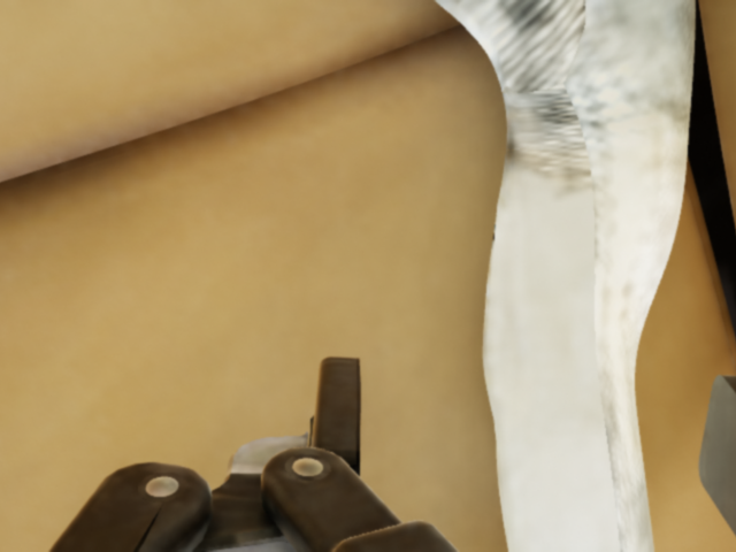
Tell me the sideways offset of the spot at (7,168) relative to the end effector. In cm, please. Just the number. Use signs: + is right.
-11.9
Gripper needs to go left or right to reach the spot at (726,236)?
right
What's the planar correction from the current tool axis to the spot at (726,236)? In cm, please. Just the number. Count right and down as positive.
[12.0, 3.2]
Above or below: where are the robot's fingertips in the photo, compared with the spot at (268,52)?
below
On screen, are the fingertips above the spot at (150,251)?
no
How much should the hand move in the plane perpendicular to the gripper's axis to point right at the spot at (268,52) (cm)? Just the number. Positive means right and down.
[-5.7, -5.7]
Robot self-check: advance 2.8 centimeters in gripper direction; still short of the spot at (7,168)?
yes
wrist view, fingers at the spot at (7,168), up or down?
up
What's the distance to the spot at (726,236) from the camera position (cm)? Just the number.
38.7
